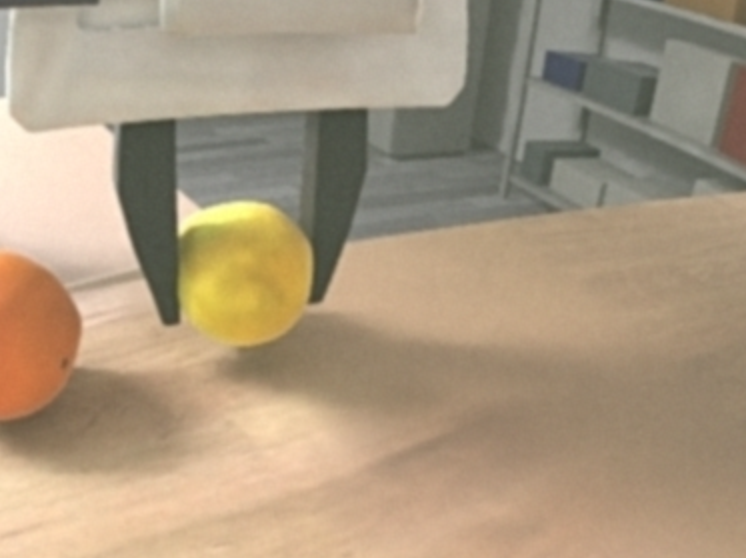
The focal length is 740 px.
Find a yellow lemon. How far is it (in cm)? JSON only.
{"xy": [241, 287], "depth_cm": 31.3}
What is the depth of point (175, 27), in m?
0.210
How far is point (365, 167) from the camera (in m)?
0.332
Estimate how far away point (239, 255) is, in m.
0.313
